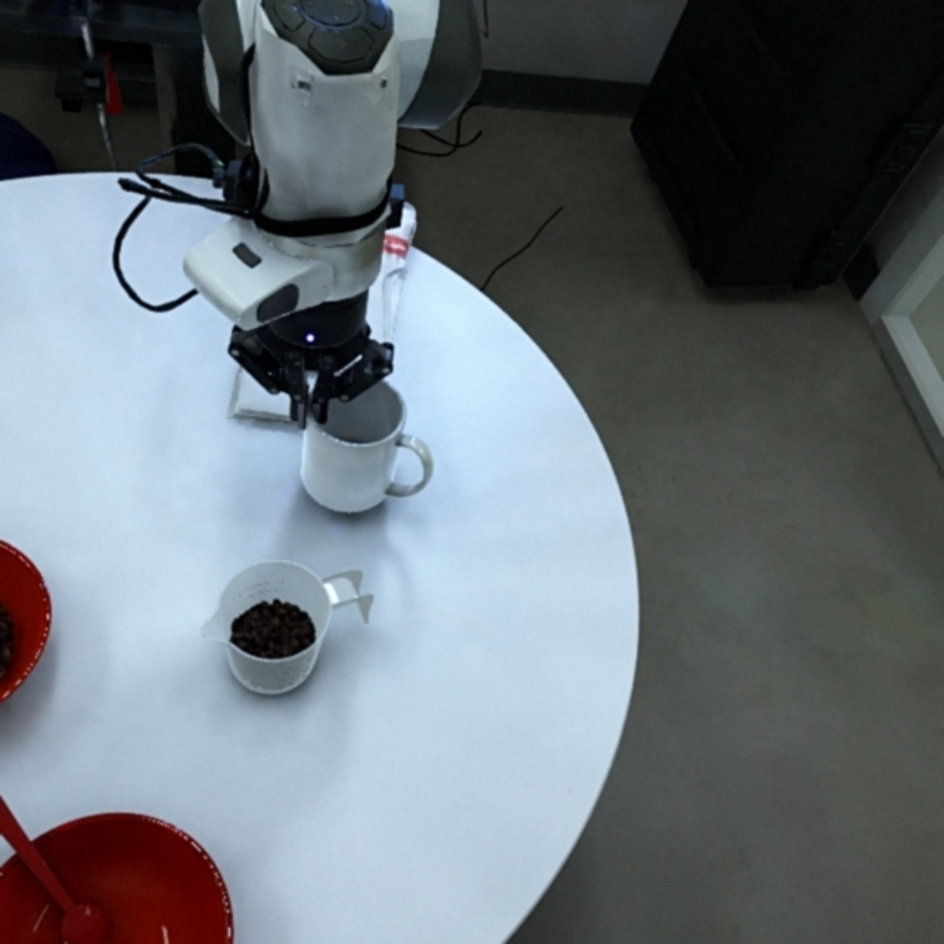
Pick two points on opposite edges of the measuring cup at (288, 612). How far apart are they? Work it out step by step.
Real size ≈ 8.3 cm
Opposite edges: (247, 566), (319, 647)
Size in pixels = √((319 − 247)² + (647 − 566)²) = 108 px
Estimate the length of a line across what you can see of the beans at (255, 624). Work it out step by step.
Real size ≈ 3.7 cm
Opposite edges: (234, 640), (274, 612)
Size in pixels = √((274 − 234)² + (640 − 612)²) = 49 px
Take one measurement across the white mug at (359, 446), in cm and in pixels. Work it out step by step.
Real size ≈ 10.4 cm
Opposite edges: (302, 454), (420, 439)
Size in pixels = √((420 − 302)² + (454 − 439)²) = 119 px
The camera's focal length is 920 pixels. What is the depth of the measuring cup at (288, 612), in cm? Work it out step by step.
Depth = focal length × real size / size in pixels = 920 × 8.3 / 108 = 70.7 cm
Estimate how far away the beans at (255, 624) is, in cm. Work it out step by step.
Depth = focal length × real size / size in pixels = 920 × 3.7 / 49 = 69.5 cm
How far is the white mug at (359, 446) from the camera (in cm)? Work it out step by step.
Depth = focal length × real size / size in pixels = 920 × 10.4 / 119 = 80.4 cm
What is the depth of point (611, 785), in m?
1.49
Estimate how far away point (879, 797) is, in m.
1.57
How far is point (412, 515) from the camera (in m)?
0.85
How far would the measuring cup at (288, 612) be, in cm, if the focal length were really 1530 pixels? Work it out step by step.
Depth = focal length × real size / size in pixels = 1530 × 8.3 / 108 = 117.6 cm
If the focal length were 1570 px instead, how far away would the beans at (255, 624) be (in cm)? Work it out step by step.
Depth = focal length × real size / size in pixels = 1570 × 3.7 / 49 = 118.6 cm
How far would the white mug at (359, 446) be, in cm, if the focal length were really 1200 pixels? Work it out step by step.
Depth = focal length × real size / size in pixels = 1200 × 10.4 / 119 = 104.9 cm
